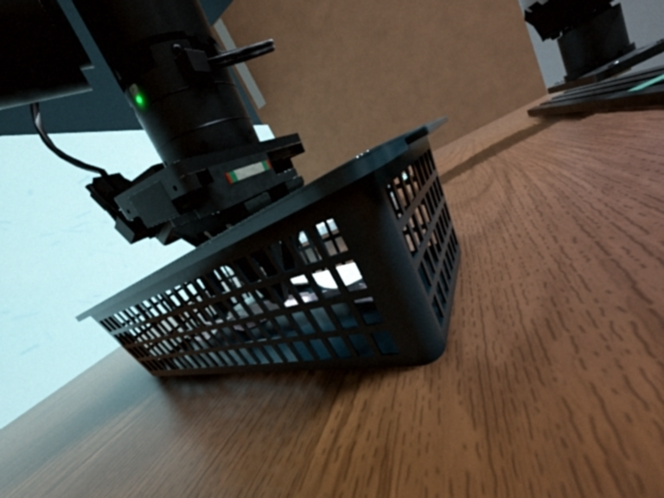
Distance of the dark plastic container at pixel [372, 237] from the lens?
around 8.6 centimetres

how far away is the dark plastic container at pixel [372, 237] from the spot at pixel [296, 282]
around 10.9 centimetres

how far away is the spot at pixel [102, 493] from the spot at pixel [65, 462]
around 8.4 centimetres

